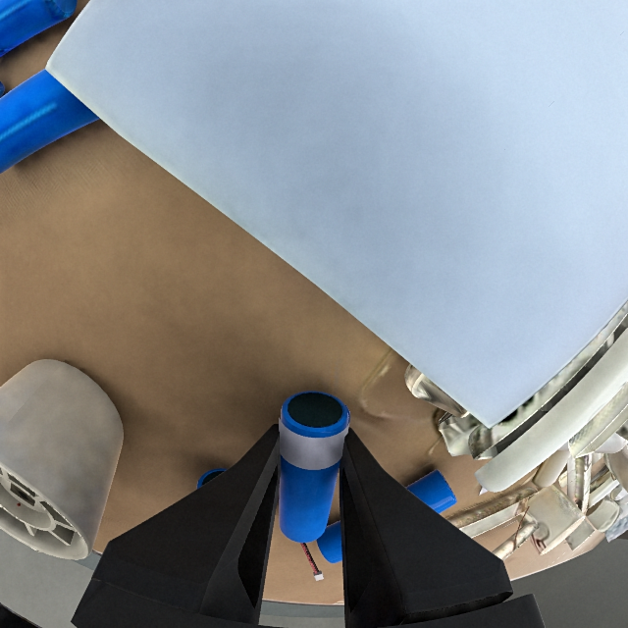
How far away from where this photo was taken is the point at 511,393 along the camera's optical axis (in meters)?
0.067

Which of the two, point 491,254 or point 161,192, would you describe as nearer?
point 491,254

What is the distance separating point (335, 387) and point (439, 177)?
8.5cm

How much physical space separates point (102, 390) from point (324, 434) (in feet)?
0.264

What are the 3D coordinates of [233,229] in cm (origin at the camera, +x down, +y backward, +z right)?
(-2.4, -8.5, -2.3)

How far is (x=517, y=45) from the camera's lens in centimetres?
2.9

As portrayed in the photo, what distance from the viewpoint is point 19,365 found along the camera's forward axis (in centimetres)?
8.5

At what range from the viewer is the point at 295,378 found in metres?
0.107

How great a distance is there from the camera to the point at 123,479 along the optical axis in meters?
0.113

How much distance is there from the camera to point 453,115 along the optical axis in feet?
0.120

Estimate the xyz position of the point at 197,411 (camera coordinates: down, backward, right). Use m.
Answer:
(0.036, -0.105, -0.043)

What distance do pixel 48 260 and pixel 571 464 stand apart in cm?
36.1

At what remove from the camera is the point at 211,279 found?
0.089m

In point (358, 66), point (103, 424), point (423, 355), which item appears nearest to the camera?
point (358, 66)

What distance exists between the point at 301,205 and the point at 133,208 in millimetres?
63

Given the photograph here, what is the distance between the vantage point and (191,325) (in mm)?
93

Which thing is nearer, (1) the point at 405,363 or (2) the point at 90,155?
(2) the point at 90,155

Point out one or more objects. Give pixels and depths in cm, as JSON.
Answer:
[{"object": "blue battery", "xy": [306, 510], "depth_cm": 10.3}, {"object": "white housing", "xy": [53, 484], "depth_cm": 5.2}, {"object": "heap cover", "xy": [607, 378], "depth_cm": 7.8}]
